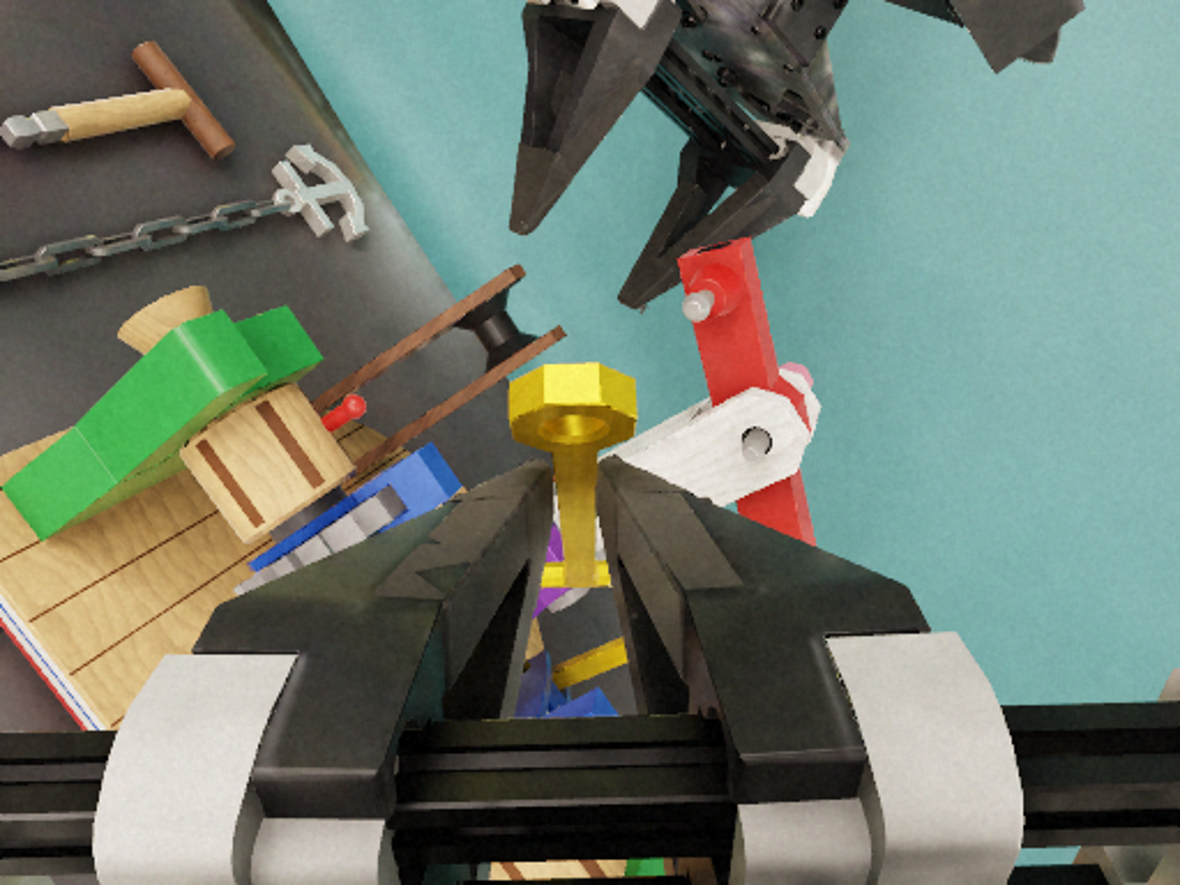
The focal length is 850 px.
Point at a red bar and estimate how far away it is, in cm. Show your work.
Position in the image: (710, 293)
Edge pixels: (700, 357), (771, 334)
Apparent size = sqrt((771 - 700)^2 + (357 - 334)^2) = 75 px
Physical size ≈ 2.6 cm
Distance = focal length * physical size / apparent size = 850 * 2.6 / 75 = 29.5 cm
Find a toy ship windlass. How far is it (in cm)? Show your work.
Position in the image: (273, 480)
Edge pixels: (214, 502), (366, 401)
Apparent size = sqrt((366 - 214)^2 + (502 - 401)^2) = 182 px
Physical size ≈ 5.7 cm
Distance = focal length * physical size / apparent size = 850 * 5.7 / 182 = 26.6 cm
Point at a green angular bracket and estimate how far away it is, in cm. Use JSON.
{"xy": [180, 374], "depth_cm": 23.9}
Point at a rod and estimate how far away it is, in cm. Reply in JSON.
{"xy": [556, 404], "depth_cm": 12.7}
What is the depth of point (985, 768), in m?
0.072
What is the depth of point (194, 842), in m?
0.069
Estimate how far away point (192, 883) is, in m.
0.069
